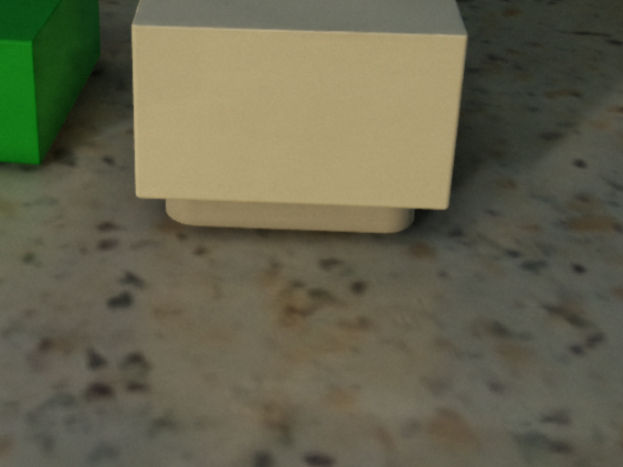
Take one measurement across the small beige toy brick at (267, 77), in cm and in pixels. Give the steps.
True span: about 3.2 cm
Edges: (132, 74), (462, 83)
Span in pixels = sqrt((462 - 132)^2 + (83 - 74)^2) = 330 px
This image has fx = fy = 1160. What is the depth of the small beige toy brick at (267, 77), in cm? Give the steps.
Depth = focal length * true span / span in pixels = 1160 * 3.2 / 330 = 11.2 cm
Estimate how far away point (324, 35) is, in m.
0.11
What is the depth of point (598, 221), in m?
0.12
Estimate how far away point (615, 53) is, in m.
0.17
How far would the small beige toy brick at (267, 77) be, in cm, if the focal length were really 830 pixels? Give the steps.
Depth = focal length * true span / span in pixels = 830 * 3.2 / 330 = 8.0 cm
